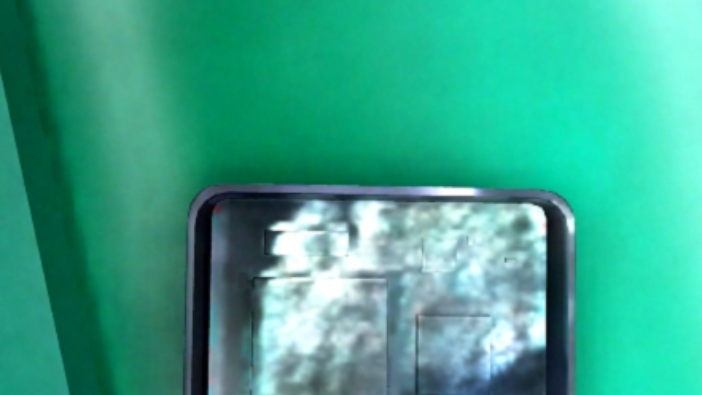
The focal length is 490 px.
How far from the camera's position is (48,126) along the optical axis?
11.0 centimetres

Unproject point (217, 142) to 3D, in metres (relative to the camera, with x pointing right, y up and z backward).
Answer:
(-0.031, 0.013, -0.112)

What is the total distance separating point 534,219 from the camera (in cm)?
10.3

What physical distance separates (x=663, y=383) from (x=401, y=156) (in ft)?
0.263

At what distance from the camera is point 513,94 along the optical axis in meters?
0.118

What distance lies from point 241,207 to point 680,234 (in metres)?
0.101

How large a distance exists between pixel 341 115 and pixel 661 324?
0.291 feet

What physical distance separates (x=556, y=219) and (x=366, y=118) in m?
0.046

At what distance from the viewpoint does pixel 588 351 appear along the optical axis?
114mm

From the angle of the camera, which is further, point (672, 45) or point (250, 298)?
point (672, 45)

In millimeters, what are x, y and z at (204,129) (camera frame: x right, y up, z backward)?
(-34, 15, -112)

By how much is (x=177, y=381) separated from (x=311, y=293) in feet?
0.132

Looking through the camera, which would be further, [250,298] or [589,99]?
[589,99]

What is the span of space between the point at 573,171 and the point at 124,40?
0.356 ft

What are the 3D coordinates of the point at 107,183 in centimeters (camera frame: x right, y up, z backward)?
(-5.6, 0.3, -10.9)

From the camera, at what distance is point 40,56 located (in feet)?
0.364

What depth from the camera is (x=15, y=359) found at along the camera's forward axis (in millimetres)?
93

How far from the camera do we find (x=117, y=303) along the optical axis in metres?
0.107

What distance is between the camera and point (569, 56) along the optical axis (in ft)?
0.394

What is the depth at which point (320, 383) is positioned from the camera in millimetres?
94
